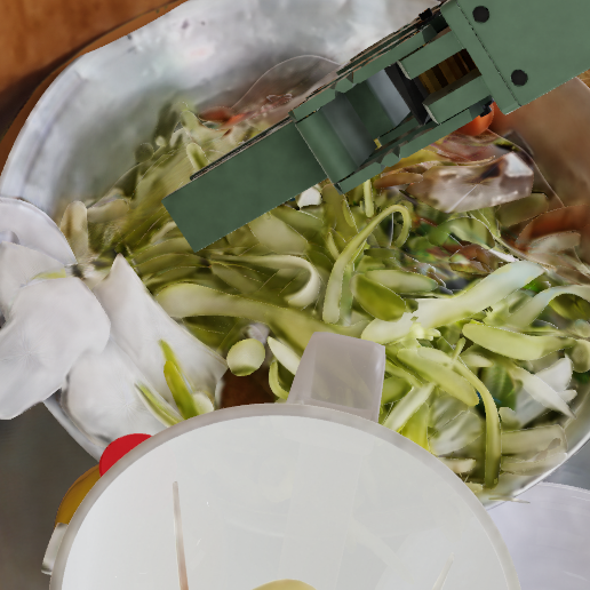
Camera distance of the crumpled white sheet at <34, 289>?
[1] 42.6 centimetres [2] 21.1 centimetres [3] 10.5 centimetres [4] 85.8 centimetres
4
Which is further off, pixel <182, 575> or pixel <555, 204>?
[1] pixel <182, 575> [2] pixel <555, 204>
2
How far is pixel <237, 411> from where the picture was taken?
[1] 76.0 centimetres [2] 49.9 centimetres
2
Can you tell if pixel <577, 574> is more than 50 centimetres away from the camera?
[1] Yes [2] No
1
